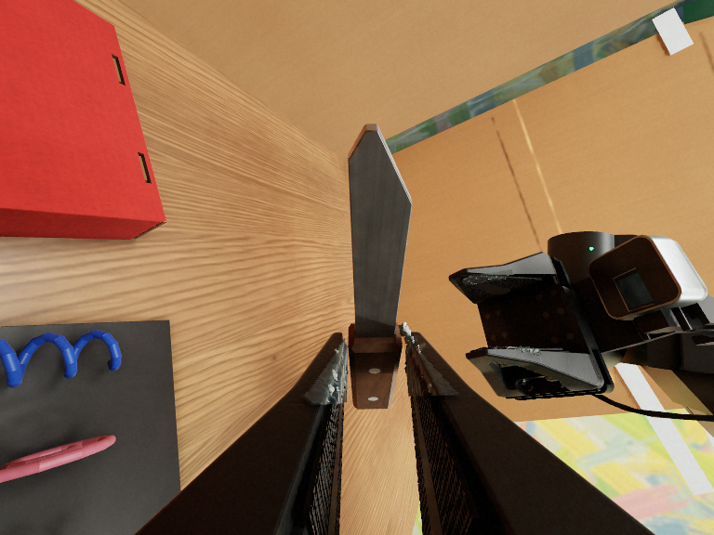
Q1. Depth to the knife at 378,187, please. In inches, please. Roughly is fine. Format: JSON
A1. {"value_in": 2}

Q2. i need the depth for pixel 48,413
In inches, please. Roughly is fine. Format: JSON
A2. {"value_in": 7}

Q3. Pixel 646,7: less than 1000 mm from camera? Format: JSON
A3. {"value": true}

